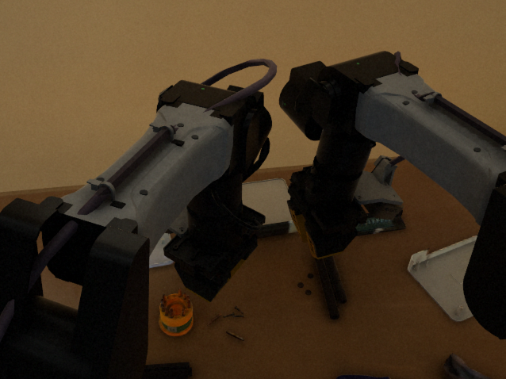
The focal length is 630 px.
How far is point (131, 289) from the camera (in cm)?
35.6
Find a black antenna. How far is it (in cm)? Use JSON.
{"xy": [338, 287], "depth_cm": 83.1}
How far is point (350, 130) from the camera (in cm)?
61.5
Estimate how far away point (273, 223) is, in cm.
93.0
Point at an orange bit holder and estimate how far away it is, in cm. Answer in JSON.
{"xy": [164, 322], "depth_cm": 78.6}
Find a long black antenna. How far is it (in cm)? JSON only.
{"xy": [321, 271], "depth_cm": 85.2}
